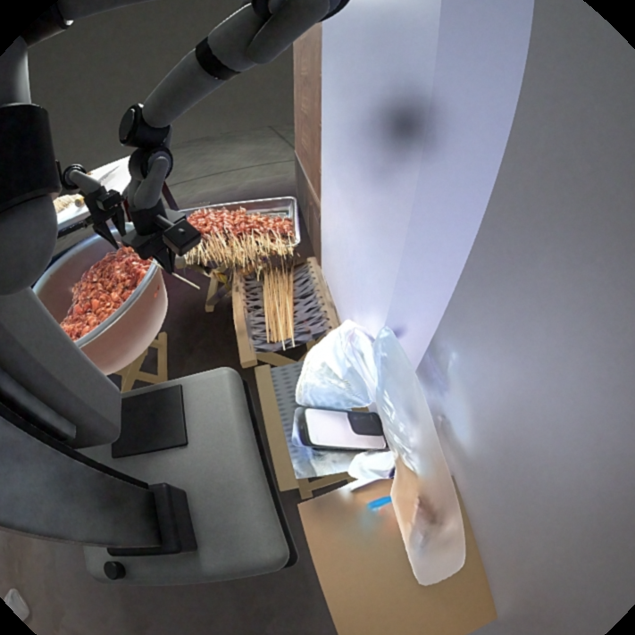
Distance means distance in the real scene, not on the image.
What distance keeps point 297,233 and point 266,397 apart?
489 mm

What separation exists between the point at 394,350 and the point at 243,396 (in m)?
0.412

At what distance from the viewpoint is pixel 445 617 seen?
9.29 inches

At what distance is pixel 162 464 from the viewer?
479 mm

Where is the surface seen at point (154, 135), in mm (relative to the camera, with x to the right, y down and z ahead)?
(-224, -252, 298)

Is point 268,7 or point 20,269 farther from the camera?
point 268,7

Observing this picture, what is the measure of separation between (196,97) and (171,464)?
622 mm

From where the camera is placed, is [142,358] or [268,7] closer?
[268,7]

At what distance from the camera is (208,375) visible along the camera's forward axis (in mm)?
626

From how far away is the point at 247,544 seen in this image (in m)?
0.390

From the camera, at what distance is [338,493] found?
393mm

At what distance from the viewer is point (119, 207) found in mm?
488

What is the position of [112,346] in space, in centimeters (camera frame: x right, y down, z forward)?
(-44.4, 6.0, 51.2)

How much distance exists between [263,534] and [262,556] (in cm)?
4.4

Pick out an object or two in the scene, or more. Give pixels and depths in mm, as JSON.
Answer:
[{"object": "brown carton", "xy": [359, 513], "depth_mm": 370}, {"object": "white phone", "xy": [304, 433], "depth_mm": 490}, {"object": "translucent bag", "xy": [405, 408], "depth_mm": 315}, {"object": "silver metal bowl", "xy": [131, 337], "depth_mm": 551}, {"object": "white plastic bag", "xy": [342, 362], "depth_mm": 471}]

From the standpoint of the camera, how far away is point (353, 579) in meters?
0.299

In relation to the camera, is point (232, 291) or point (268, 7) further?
point (232, 291)

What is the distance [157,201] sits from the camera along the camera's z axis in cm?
36.1
